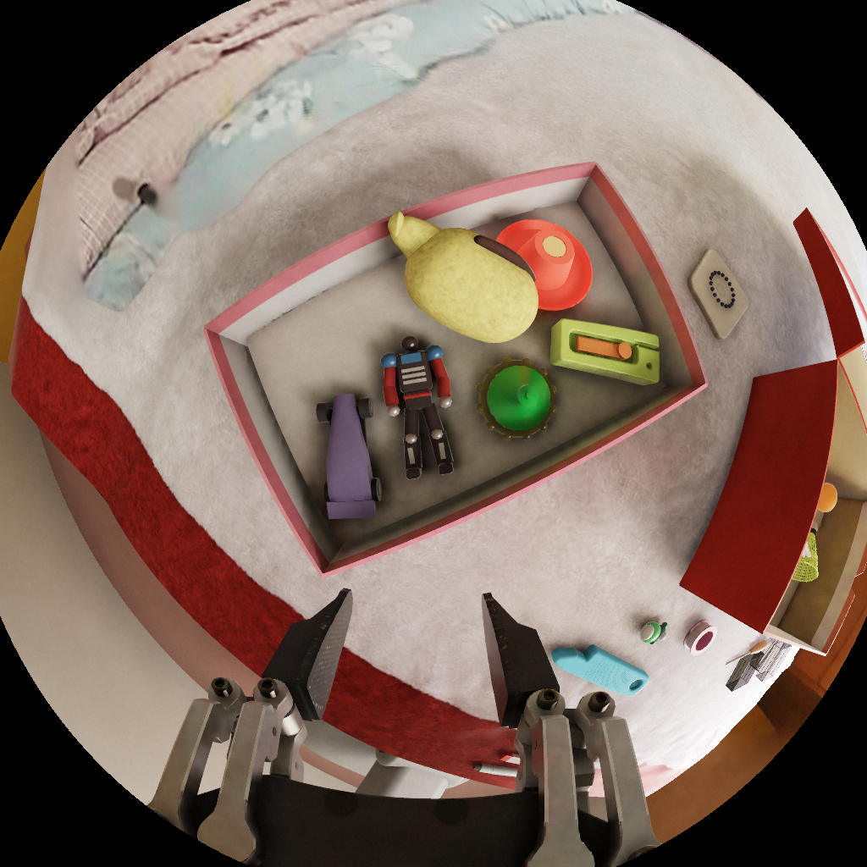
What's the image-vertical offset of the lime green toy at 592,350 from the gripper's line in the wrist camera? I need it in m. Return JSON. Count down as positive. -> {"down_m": -0.111}
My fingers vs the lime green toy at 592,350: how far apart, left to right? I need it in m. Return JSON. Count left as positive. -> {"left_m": -0.100}
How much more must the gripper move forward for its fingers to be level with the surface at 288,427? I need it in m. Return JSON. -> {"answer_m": 0.076}
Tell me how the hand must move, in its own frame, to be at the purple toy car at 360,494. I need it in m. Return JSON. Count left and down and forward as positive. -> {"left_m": 0.034, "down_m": -0.029, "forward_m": 0.055}
